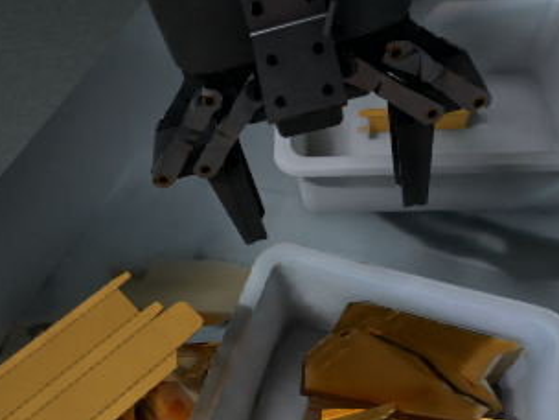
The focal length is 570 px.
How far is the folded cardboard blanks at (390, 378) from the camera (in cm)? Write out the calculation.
True span ≈ 12.2 cm
Edges: (305, 356), (474, 400)
Span in pixels = √((474 − 305)² + (400 − 356)²) = 175 px
Distance = focal length × true span ÷ span in pixels = 570 × 12.2 ÷ 175 = 39.7 cm
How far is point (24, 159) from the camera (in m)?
0.639
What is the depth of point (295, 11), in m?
0.193
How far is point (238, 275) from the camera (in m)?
0.520
